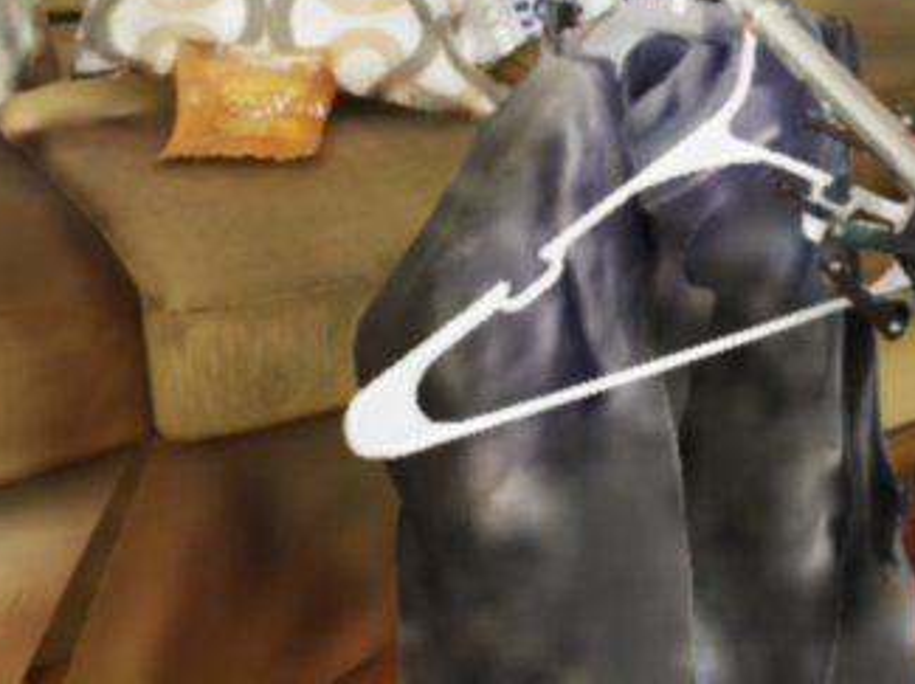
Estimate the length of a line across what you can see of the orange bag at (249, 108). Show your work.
True size: about 13.9 cm
Opposite edges: (178, 108), (329, 108)
Apparent size = 329 - 178 = 151 px
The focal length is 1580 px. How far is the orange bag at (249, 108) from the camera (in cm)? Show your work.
Distance from the camera = focal length * true size / apparent size = 1580 * 13.9 / 151 = 145.4 cm
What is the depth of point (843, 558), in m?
1.209
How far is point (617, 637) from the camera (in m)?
0.979
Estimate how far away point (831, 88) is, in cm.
64.6
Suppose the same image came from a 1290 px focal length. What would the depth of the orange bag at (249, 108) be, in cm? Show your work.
Distance from the camera = focal length * true size / apparent size = 1290 * 13.9 / 151 = 118.7 cm
